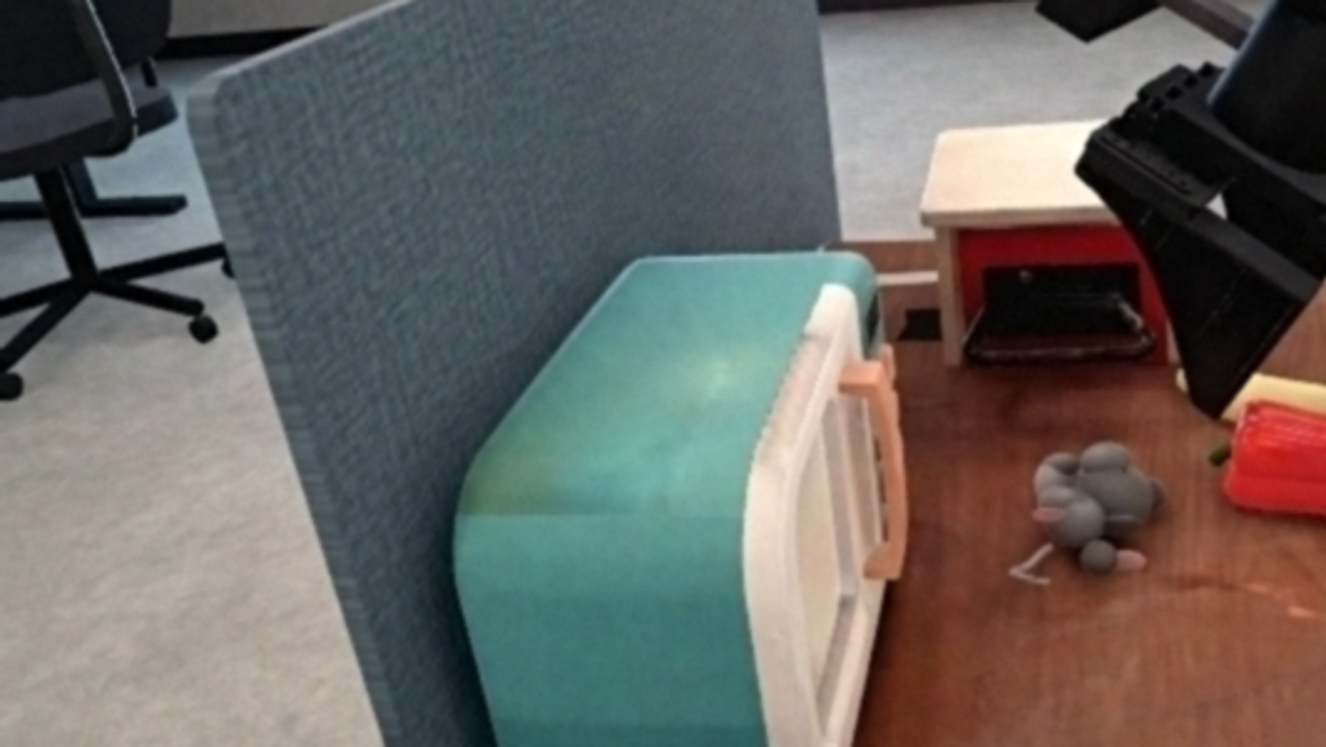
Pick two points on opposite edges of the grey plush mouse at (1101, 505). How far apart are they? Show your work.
Physical span ≈ 5.0 cm
Edges: (1062, 545), (1139, 468)
Span in pixels = √((1139 - 1062)² + (545 - 468)²) = 109 px
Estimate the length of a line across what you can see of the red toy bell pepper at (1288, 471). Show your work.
Physical span ≈ 4.7 cm
Edges: (1279, 509), (1303, 408)
Span in pixels = √((1303 - 1279)² + (509 - 408)²) = 104 px
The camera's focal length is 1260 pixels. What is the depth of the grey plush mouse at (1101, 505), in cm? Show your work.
Distance = focal length · physical span / span in pixels = 1260 · 5.0 / 109 = 57.8 cm
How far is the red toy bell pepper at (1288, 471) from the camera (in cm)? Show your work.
Distance = focal length · physical span / span in pixels = 1260 · 4.7 / 104 = 56.9 cm
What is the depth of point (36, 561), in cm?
192.9
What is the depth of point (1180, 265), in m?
0.50
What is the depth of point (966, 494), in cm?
62.0
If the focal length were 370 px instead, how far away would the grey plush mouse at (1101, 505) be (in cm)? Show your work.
Distance = focal length · physical span / span in pixels = 370 · 5.0 / 109 = 17.0 cm
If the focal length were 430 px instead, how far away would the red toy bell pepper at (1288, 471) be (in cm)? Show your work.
Distance = focal length · physical span / span in pixels = 430 · 4.7 / 104 = 19.4 cm
